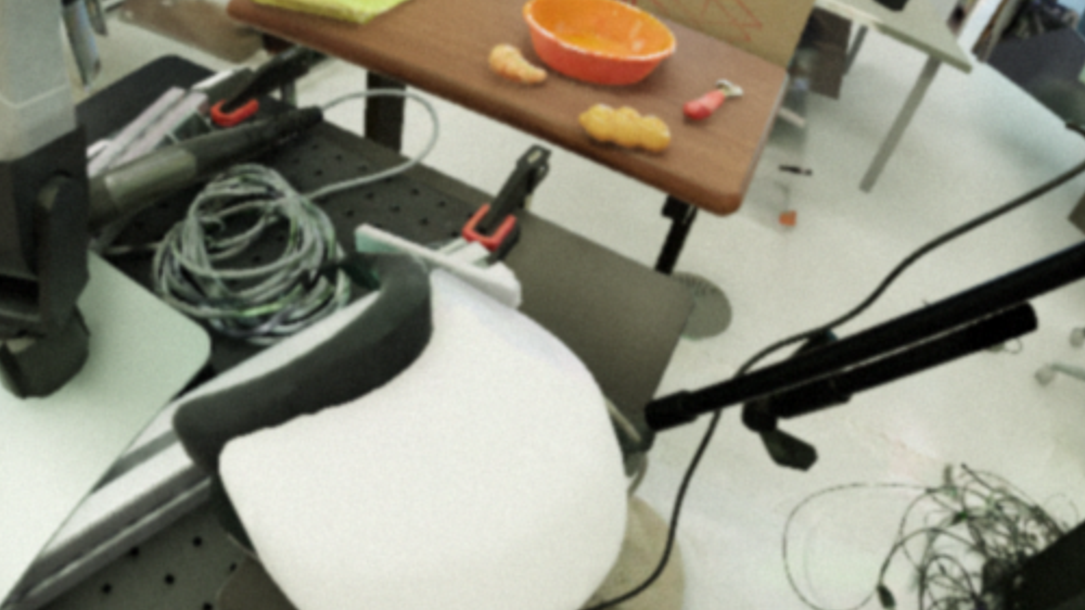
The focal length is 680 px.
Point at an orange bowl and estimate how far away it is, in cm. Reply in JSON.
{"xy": [615, 27], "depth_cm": 73.0}
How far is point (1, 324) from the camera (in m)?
0.228
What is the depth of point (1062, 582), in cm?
96.5
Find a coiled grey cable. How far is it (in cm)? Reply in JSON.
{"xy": [194, 246], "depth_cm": 37.8}
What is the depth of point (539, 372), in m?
0.263
